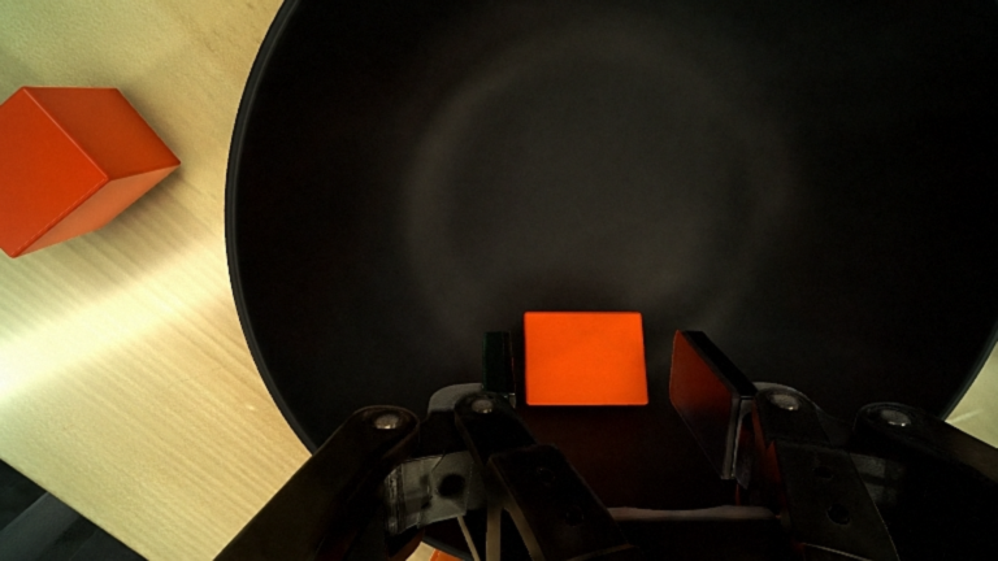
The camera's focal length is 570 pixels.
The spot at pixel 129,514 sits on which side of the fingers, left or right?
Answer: Left.
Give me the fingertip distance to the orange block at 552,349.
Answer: 1.3 cm.
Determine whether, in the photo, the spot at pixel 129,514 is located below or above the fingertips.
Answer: Below.
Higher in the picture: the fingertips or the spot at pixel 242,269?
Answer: The spot at pixel 242,269.
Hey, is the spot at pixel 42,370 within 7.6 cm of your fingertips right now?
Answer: No.
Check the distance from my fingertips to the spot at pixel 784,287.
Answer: 6.8 cm.
